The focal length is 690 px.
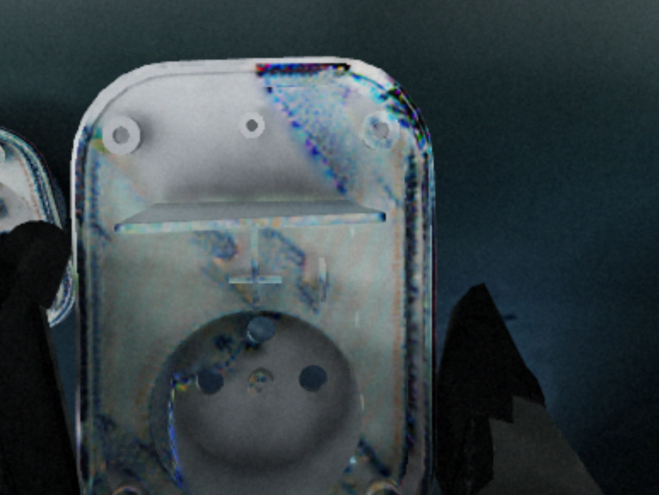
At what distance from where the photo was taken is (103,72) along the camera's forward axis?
0.544 feet

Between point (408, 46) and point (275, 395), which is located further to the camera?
point (408, 46)

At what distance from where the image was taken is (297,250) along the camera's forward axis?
0.363ft

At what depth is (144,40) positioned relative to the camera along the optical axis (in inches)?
6.41

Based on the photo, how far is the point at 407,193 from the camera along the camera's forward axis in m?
0.111

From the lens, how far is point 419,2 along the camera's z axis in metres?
0.165

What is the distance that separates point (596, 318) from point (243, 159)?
0.483ft

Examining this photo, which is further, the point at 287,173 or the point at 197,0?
the point at 197,0

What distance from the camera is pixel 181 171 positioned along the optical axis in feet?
0.352

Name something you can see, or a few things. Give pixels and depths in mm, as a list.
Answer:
- white housing [188,466]: 121 mm

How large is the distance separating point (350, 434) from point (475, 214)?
9.3 centimetres

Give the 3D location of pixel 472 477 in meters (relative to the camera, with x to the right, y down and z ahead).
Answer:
(0.019, 0.031, 0.098)

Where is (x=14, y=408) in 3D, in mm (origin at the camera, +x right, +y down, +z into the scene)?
(-44, 22, 93)

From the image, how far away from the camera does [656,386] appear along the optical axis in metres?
0.233

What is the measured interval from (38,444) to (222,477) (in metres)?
0.036

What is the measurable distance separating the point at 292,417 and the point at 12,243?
63 millimetres

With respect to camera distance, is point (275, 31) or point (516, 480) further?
point (275, 31)

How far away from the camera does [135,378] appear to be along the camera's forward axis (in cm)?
11.1
